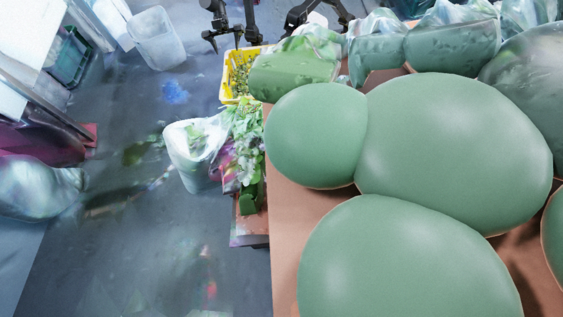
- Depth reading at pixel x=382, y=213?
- 40.3cm
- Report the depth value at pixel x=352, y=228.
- 39.9cm
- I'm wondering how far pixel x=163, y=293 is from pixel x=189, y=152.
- 63.5cm
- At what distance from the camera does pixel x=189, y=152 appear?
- 109.2cm
